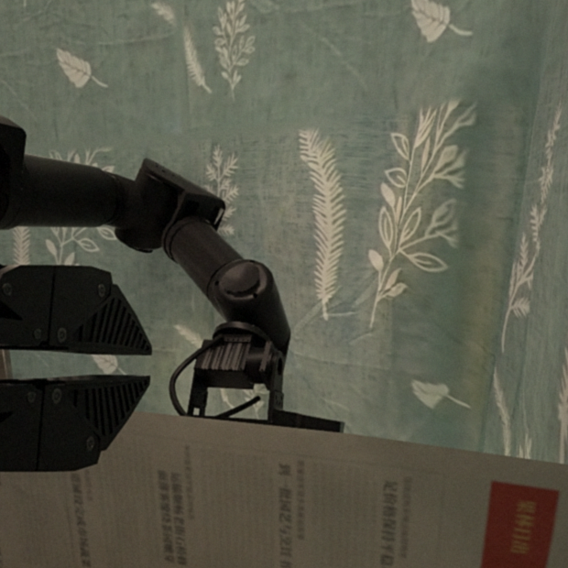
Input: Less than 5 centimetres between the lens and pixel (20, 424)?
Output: no
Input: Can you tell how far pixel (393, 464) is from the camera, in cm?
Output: roughly 21.6 centimetres
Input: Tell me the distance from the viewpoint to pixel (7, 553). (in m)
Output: roughly 0.297 metres
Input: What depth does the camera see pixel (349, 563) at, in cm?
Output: roughly 23.1 centimetres
